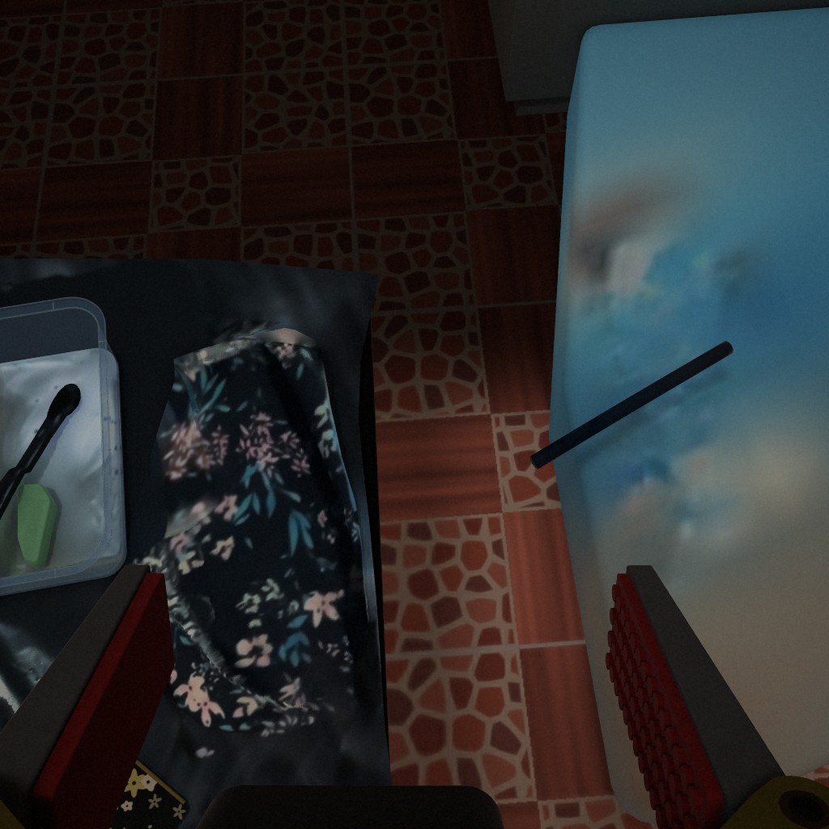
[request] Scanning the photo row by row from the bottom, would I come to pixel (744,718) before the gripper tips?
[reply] Yes.
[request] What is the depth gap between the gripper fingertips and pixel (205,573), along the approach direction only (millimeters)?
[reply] Around 343 millimeters forward.
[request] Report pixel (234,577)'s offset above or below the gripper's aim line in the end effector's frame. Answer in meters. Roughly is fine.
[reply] Move 0.21 meters down.
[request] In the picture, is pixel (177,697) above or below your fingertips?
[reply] In the picture, pixel (177,697) is below the fingertips.
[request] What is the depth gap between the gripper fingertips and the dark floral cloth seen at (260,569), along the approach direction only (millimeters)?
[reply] Around 346 millimeters forward.
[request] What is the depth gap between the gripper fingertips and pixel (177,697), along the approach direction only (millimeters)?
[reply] Around 291 millimeters forward.
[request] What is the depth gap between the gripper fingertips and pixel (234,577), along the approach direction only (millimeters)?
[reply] Around 341 millimeters forward.
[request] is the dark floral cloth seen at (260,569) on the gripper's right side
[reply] No
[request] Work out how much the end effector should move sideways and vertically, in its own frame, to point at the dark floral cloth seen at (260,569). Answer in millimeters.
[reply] Move 96 millimeters left and 205 millimeters down.
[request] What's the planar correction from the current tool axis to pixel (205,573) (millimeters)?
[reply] Move 131 millimeters left and 206 millimeters down.
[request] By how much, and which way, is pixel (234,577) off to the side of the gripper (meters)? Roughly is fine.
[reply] 0.11 meters left or so.
